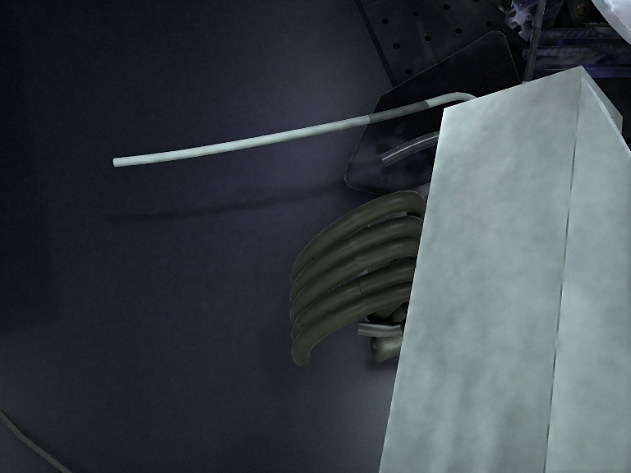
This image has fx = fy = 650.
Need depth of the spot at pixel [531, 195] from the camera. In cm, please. About 13.5 cm.
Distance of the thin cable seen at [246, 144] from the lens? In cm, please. About 38.1 cm.
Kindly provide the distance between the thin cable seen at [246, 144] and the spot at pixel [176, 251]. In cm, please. About 9.7 cm.
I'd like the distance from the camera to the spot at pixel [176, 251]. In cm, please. About 43.2 cm.
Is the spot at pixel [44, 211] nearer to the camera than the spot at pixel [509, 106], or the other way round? The spot at pixel [509, 106].
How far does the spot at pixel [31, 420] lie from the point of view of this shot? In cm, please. About 38.5 cm.
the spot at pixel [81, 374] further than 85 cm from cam No.
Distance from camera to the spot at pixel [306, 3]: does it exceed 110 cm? No.
